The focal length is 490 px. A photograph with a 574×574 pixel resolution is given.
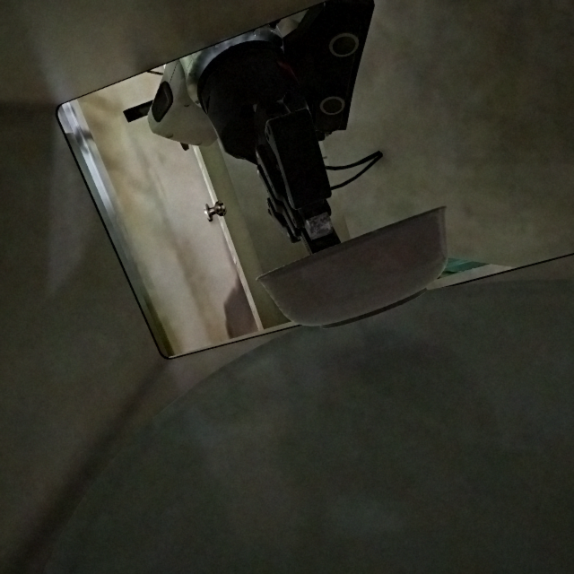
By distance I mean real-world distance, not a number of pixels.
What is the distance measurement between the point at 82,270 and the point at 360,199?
1.398 ft

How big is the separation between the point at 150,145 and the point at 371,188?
840mm

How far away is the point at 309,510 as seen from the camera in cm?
18.6

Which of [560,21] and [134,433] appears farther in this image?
[560,21]

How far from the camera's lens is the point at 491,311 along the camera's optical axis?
293 mm

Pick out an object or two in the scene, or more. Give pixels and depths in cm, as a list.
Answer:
- pink bowl (349, 273): 23.8 cm

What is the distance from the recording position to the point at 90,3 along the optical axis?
19.0cm

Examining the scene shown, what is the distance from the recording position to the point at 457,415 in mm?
212

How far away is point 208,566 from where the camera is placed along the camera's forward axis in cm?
17.6

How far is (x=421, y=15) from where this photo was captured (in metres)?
0.444

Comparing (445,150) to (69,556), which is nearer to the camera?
(69,556)

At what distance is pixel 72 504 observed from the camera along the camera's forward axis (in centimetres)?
25.2

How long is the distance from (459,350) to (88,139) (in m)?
0.863

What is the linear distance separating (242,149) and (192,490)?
0.259 meters

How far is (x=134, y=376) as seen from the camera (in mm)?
359

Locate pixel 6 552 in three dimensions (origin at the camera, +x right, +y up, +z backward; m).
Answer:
(-0.124, -0.117, -0.216)

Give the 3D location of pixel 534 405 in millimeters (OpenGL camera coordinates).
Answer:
(102, -49, -202)

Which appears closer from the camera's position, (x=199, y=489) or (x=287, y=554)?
(x=287, y=554)
